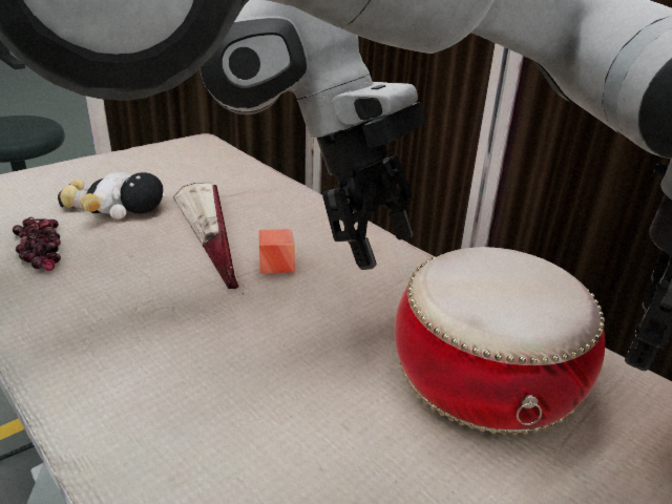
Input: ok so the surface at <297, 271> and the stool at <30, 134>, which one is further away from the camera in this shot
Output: stool at <30, 134>
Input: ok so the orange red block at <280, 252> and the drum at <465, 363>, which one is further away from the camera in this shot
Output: orange red block
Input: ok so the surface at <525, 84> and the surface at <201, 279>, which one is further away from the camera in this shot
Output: surface at <525, 84>
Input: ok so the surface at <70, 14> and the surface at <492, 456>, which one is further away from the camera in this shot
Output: surface at <492, 456>
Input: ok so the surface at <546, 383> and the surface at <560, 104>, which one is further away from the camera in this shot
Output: surface at <560, 104>
